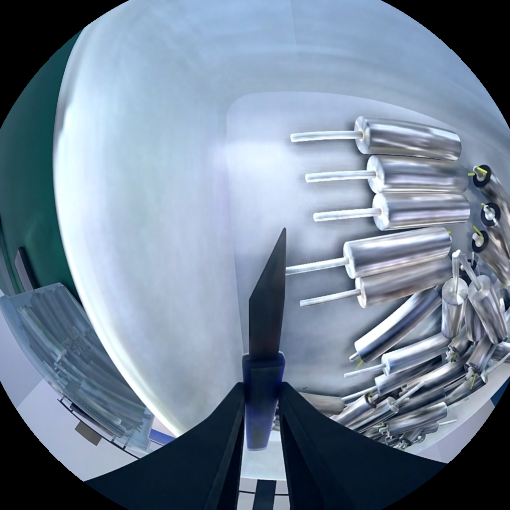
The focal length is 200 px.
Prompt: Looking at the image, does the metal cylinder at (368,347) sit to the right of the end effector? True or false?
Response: True.

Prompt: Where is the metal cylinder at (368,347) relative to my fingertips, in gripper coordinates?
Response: Right by 5.3 cm, up by 1.5 cm, forward by 0.7 cm.

